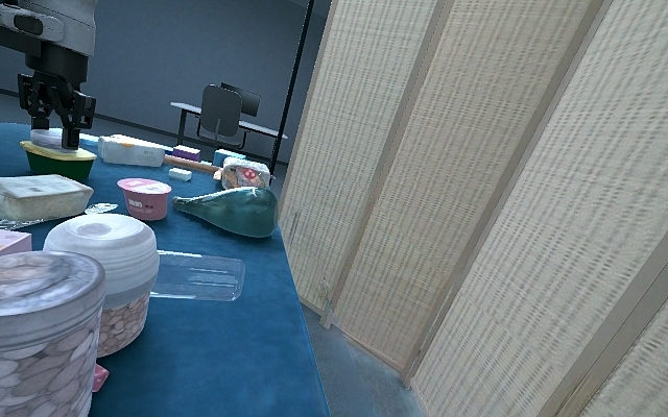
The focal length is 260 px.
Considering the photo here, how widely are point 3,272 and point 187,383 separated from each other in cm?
15.2

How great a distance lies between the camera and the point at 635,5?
720mm

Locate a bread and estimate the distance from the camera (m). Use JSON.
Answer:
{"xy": [43, 203], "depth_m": 0.354}

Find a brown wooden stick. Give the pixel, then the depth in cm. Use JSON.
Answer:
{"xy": [190, 164], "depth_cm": 79.9}

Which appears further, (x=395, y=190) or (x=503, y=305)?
(x=395, y=190)

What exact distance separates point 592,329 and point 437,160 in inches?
27.59

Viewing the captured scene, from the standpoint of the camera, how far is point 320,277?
4.718ft

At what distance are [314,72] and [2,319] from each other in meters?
1.43

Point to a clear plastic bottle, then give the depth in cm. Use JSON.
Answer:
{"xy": [173, 270], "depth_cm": 28.5}

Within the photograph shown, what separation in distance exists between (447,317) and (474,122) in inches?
31.25

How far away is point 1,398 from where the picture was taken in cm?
12.9

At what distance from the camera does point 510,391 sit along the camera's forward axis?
0.77 m

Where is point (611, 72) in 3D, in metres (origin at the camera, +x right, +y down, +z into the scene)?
(0.775, -0.381, 0.733)

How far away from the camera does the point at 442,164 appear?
3.552ft

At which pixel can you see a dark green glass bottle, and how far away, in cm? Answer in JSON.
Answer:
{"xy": [246, 214], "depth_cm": 46.6}

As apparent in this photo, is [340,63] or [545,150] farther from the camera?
[340,63]

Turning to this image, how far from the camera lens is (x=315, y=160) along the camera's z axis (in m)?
1.38

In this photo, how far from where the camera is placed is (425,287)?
1162 mm

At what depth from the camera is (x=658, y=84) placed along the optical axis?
24.59 inches

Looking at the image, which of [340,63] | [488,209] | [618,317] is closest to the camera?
[618,317]

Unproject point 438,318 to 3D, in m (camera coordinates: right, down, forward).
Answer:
(0.454, 0.477, 1.137)
